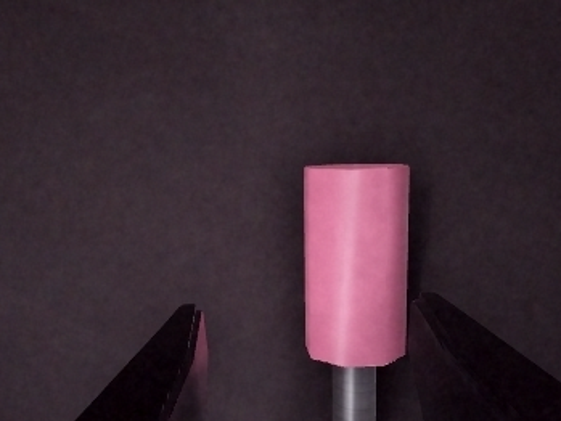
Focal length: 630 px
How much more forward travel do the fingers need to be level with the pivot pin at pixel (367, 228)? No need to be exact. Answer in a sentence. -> Projected onto the approach axis, the distance from the fingertips to the pivot pin comes to 2cm.
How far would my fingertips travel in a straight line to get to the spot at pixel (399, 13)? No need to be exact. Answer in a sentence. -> From the end effector fingertips to the spot at pixel (399, 13) it is 7cm.
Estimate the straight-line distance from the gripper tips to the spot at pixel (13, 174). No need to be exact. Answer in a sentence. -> From the fingertips, the distance to the spot at pixel (13, 174) comes to 7cm.
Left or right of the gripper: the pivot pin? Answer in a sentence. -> For alignment with the pivot pin, the direction of travel is right.
